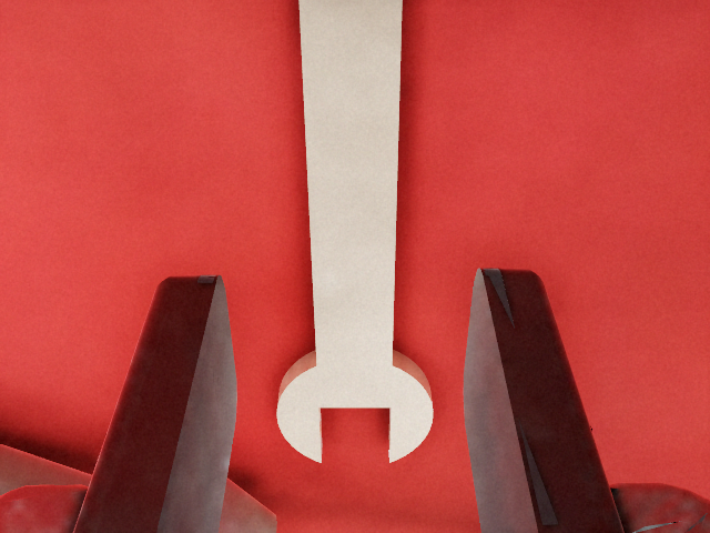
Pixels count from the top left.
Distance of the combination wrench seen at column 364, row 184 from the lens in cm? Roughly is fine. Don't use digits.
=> Ten centimetres.
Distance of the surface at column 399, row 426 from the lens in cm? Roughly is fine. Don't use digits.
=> Twelve centimetres.
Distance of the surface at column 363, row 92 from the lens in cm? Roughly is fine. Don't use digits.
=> Nine centimetres.
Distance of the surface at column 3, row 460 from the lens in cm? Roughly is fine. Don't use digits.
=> Twelve centimetres.
